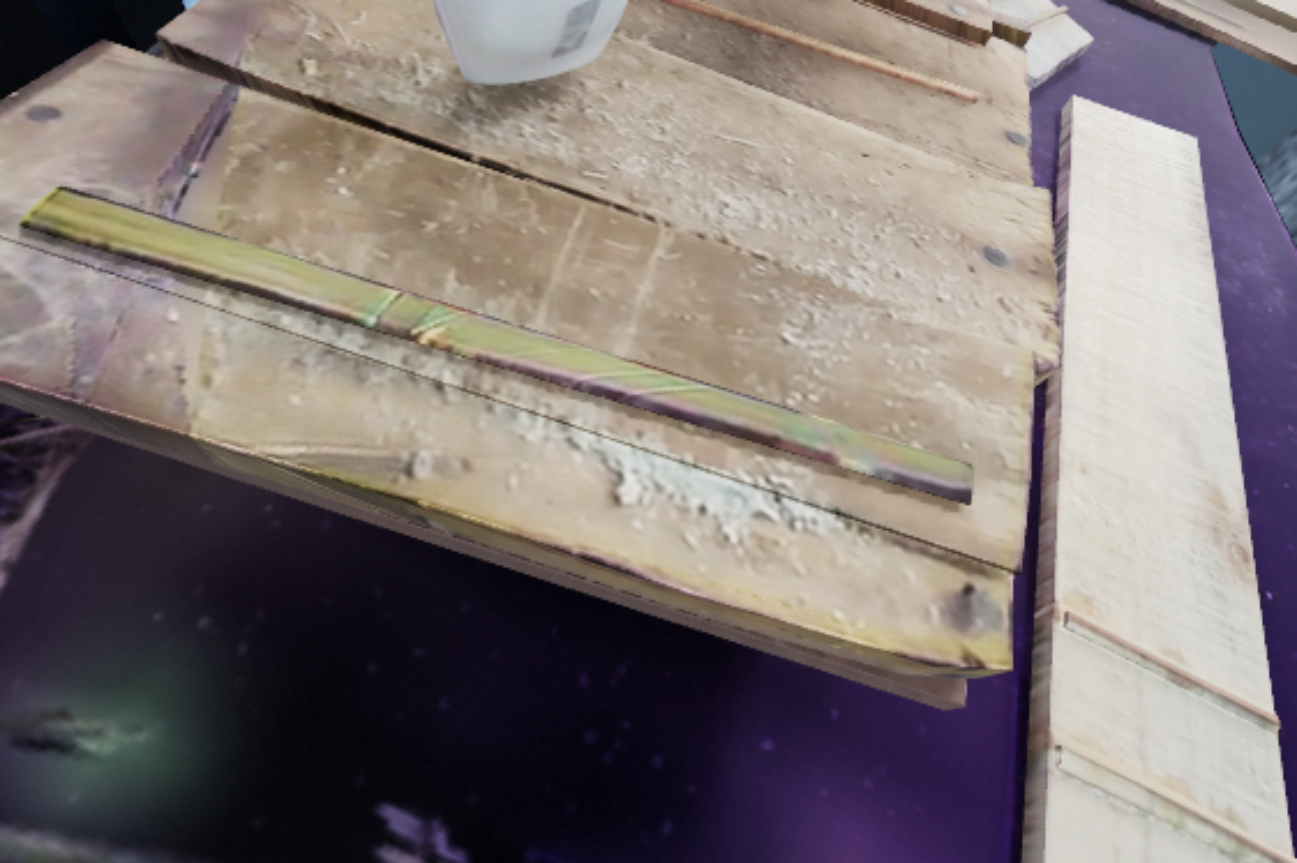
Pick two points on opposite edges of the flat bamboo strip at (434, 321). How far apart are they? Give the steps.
True size ~ 18.4 cm
Opposite edges: (34, 204), (973, 480)
Size in the image = sqrt((973 - 34)**2 + (480 - 204)**2) = 979 px
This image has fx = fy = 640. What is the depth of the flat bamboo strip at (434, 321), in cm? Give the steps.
Depth = focal length * true size / size in the image = 640 * 18.4 / 979 = 12.0 cm
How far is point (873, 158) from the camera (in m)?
0.184
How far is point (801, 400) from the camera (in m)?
0.131
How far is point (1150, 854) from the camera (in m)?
0.166
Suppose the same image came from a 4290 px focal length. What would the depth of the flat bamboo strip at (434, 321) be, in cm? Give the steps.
Depth = focal length * true size / size in the image = 4290 * 18.4 / 979 = 80.6 cm
